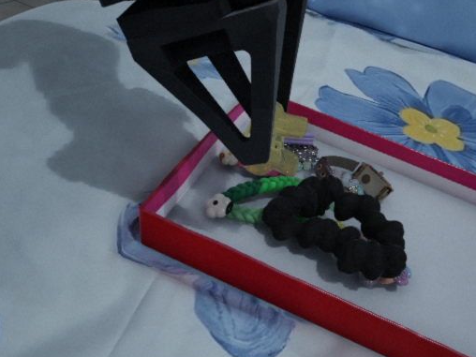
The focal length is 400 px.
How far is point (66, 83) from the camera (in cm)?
29.1
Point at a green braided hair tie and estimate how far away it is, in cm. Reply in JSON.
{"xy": [222, 207], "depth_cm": 27.4}
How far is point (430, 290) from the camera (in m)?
0.283
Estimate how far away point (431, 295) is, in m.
0.279
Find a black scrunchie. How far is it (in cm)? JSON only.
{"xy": [348, 241], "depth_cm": 25.3}
